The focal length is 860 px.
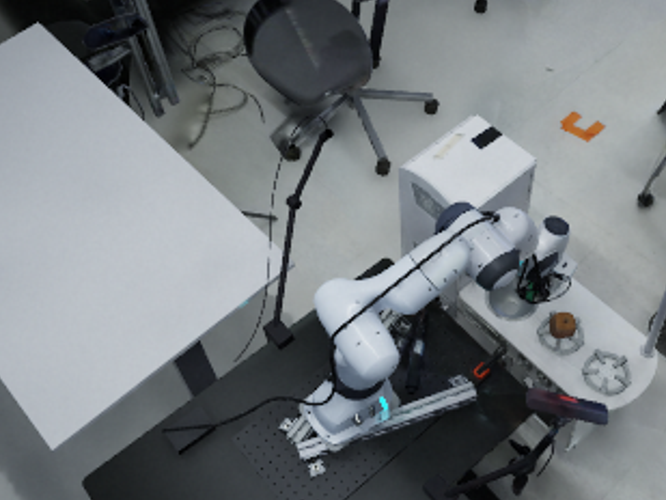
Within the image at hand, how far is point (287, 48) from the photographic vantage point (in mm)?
3234

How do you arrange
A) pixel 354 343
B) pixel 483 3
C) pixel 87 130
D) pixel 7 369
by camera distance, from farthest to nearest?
pixel 483 3, pixel 87 130, pixel 7 369, pixel 354 343

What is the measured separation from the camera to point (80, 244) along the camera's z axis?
2.523 m

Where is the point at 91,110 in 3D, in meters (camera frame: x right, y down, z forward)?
(-0.798, -0.460, 2.828)

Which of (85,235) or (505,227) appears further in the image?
(85,235)

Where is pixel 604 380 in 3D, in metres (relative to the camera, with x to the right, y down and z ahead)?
(0.767, 0.368, 2.416)

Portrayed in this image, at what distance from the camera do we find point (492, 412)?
2153 millimetres

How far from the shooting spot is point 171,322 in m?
2.347

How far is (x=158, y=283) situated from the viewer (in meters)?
2.422

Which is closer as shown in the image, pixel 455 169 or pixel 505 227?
pixel 505 227

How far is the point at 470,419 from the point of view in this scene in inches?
84.62

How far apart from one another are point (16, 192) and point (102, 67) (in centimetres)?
74.1

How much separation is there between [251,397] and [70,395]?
1.551 feet

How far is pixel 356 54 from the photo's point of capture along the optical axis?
3.190m

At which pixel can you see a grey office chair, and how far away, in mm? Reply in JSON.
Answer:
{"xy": [337, 48], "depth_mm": 3211}

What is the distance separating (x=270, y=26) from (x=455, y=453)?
1905 mm

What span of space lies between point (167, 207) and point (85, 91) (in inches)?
24.21

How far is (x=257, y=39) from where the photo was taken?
328.6 cm
